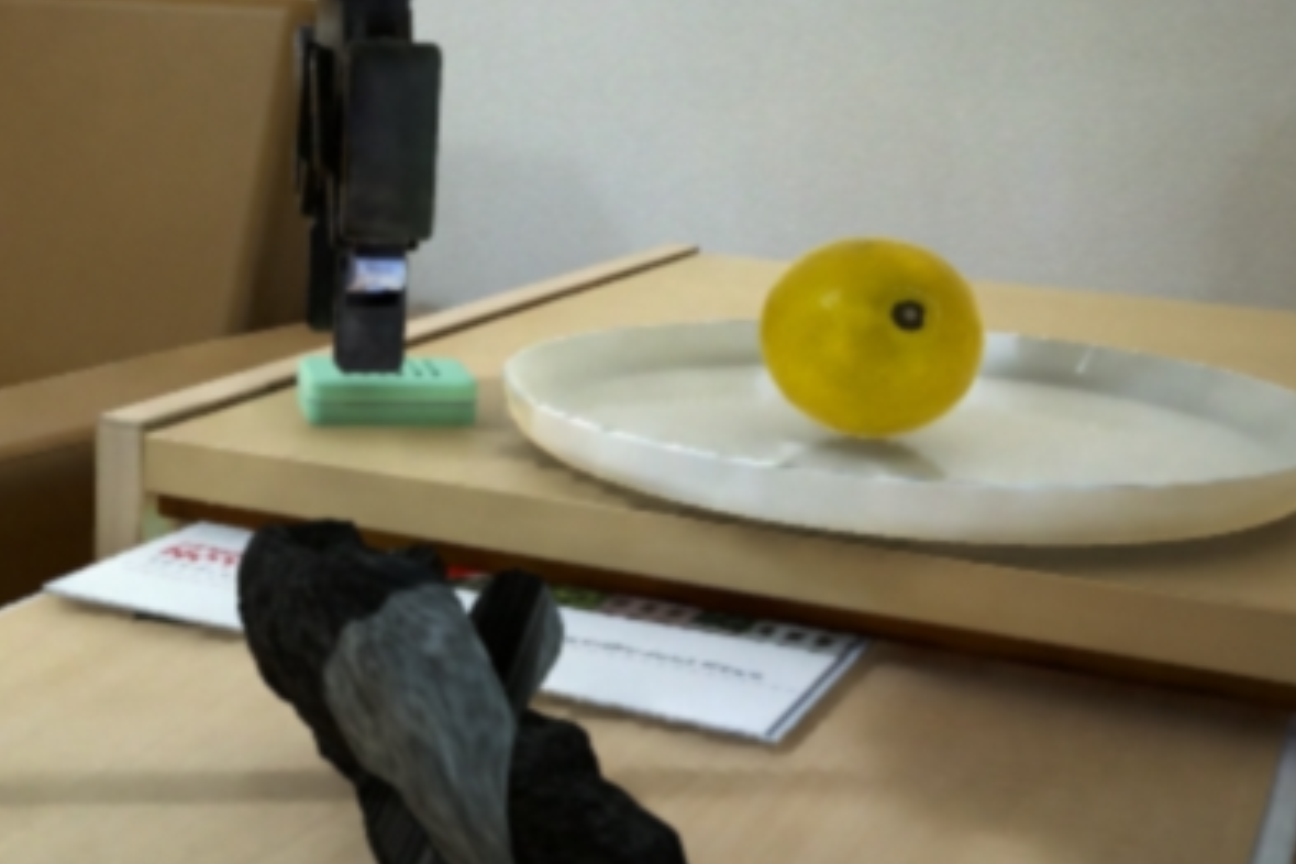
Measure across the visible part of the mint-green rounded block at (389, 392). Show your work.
Physical size ≈ 6.0 cm
Opposite edges: (296, 392), (478, 392)
Apparent size = 478 − 296 = 182 px
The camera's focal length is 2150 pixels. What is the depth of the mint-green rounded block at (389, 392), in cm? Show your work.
Depth = focal length × physical size / apparent size = 2150 × 6.0 / 182 = 70.9 cm
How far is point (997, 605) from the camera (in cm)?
57.2
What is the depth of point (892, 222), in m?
1.303
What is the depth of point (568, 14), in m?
1.376
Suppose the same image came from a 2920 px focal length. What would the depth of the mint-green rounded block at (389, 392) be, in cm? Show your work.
Depth = focal length × physical size / apparent size = 2920 × 6.0 / 182 = 96.3 cm
